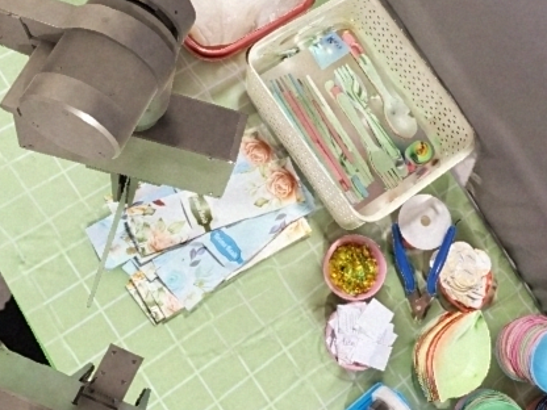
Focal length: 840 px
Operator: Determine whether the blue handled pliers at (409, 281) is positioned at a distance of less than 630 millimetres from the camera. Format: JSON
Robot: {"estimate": false}
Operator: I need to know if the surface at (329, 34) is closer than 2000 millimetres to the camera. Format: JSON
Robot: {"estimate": true}
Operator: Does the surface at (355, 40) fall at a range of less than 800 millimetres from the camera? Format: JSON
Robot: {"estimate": false}
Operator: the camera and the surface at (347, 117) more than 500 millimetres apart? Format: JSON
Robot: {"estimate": true}
